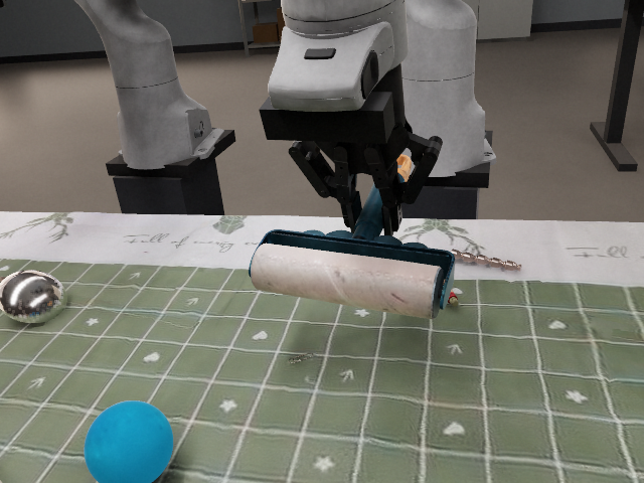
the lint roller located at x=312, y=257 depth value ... 48.2 cm
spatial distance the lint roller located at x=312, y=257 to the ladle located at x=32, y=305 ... 34.0 cm
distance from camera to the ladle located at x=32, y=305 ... 61.5 cm
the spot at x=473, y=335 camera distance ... 55.4 cm
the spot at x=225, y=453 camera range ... 44.7 cm
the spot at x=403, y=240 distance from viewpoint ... 73.0 cm
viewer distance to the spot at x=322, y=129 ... 39.7 cm
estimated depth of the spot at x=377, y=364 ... 52.3 cm
